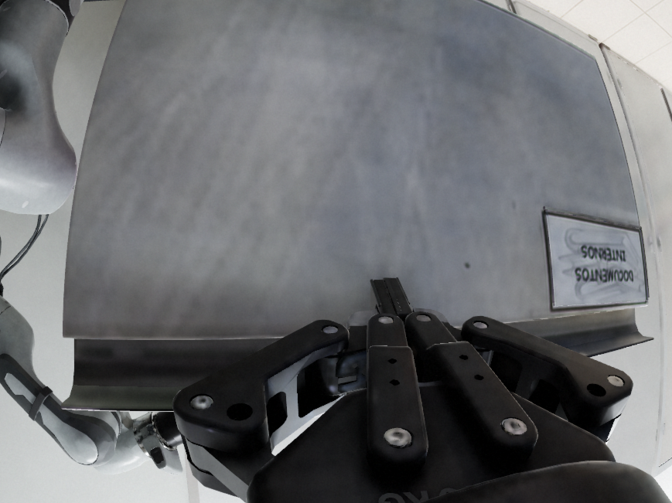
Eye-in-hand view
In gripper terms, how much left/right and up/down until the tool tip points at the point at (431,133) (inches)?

Right by 1.5 in and up by 2.8 in

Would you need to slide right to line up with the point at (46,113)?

No

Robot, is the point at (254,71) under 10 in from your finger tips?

Yes

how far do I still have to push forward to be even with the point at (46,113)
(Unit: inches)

About 9.0 in

